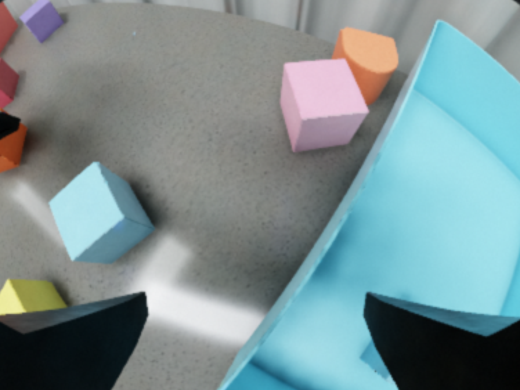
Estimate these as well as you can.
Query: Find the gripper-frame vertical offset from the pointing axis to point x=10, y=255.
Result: 34 millimetres down
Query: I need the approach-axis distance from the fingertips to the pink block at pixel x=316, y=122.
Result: 102 millimetres
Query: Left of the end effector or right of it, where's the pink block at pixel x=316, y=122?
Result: Right
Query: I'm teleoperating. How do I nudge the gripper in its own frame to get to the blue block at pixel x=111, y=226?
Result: 98 millimetres left, then 18 millimetres up, then 71 millimetres forward
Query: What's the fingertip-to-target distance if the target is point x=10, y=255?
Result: 313 millimetres
